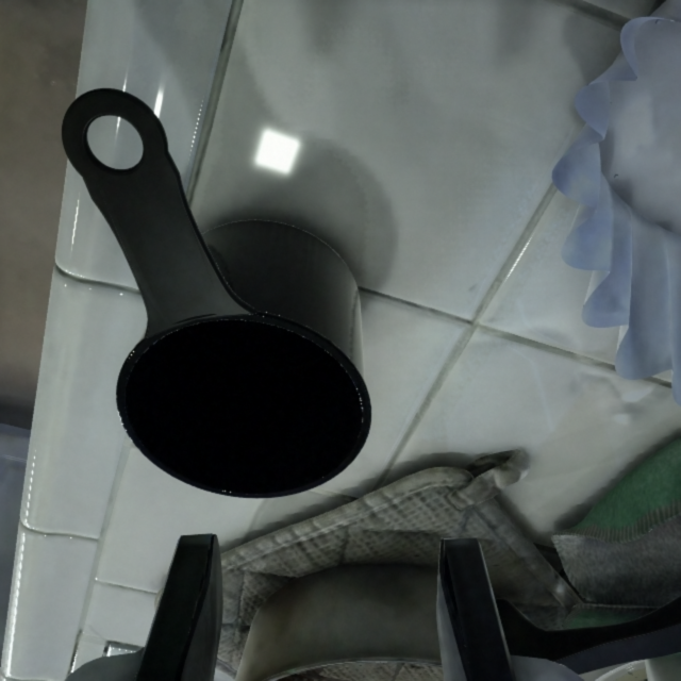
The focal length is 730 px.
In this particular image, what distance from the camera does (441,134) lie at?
22.9cm

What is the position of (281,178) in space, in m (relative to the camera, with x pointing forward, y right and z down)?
(0.239, -0.019, -0.053)

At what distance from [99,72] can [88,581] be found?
273mm

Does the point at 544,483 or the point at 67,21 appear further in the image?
the point at 67,21

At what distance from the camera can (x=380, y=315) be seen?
273 mm

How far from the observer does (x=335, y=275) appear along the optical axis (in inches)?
9.45

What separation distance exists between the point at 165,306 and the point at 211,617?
0.314ft

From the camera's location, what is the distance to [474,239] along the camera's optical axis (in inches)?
9.93

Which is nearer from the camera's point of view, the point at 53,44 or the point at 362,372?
the point at 362,372

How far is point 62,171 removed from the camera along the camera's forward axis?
4.054ft

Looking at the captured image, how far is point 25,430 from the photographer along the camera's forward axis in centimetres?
161.9

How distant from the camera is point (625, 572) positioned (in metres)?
0.333

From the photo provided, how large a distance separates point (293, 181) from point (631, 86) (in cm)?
10.7

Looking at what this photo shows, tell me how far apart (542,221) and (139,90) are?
0.136 m

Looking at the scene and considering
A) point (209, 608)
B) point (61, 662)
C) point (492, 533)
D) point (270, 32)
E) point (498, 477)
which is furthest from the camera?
point (61, 662)

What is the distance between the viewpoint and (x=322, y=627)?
325 millimetres

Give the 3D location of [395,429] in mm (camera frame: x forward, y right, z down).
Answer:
(310, 23, 38)

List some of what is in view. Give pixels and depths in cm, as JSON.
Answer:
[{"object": "small black cup", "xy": [231, 418], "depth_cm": 26.8}]
